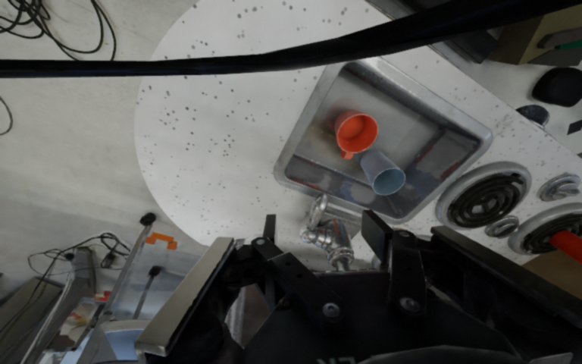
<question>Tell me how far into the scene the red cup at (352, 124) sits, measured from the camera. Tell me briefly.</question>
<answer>320 millimeters from the camera.</answer>
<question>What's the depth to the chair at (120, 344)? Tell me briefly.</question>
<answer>795 millimeters or so.</answer>
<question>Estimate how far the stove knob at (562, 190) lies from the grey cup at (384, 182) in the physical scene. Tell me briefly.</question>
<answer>approx 262 millimeters</answer>
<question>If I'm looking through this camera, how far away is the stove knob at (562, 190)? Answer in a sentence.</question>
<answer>That's 321 millimeters.</answer>
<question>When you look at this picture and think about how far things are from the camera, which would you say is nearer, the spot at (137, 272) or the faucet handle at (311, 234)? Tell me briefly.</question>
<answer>Looks like the faucet handle at (311, 234).</answer>
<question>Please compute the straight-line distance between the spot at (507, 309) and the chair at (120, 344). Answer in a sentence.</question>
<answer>It comes to 1161 millimeters.</answer>
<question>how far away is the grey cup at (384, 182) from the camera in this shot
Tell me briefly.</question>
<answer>Looks like 342 millimeters.</answer>
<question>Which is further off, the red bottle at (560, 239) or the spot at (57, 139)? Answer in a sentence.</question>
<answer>The spot at (57, 139) is the more distant one.</answer>
